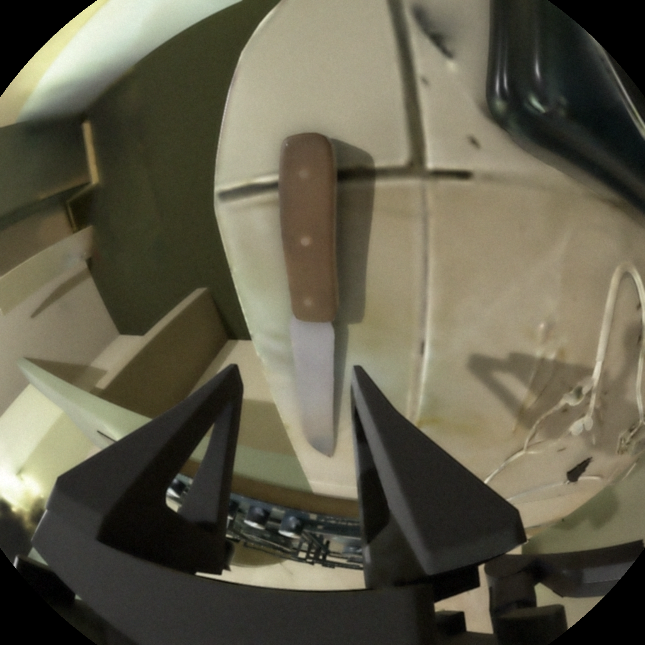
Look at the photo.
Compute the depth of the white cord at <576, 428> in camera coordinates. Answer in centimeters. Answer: Close to 14.0 cm.
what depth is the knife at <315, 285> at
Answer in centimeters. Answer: It's roughly 16.5 cm from the lens.
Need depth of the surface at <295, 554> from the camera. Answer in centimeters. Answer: 42.9 cm or so.
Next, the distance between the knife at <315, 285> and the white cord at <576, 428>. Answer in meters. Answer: It comes to 0.240 m.
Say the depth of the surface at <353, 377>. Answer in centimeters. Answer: About 9.4 cm.
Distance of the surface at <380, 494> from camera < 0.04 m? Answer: no
